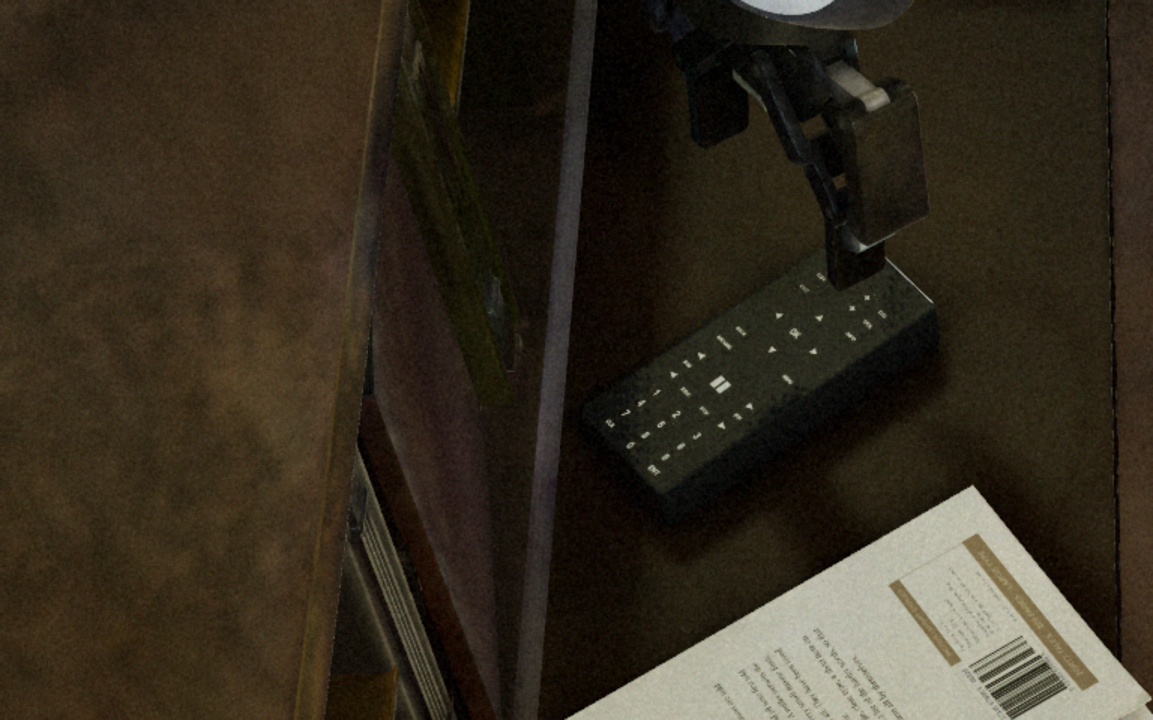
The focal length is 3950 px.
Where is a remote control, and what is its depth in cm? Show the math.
Location: (673, 462)
Edges: (618, 472), (906, 276)
Size in pixels = √((906 - 618)² + (472 - 276)²) = 348 px
Real size ≈ 14.0 cm
Distance from the camera = focal length × real size / size in pixels = 3950 × 14.0 / 348 = 158.9 cm
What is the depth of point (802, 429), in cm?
155.1
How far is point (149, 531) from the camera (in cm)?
127.1
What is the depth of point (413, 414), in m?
1.401
